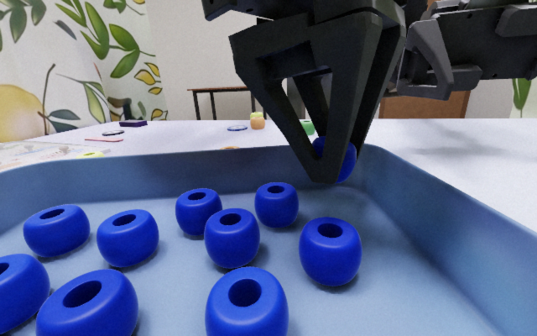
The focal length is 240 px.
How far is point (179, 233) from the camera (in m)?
0.146
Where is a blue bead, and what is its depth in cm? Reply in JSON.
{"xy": [140, 239], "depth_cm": 11.9}
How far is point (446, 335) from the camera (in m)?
0.082
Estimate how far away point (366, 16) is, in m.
0.081
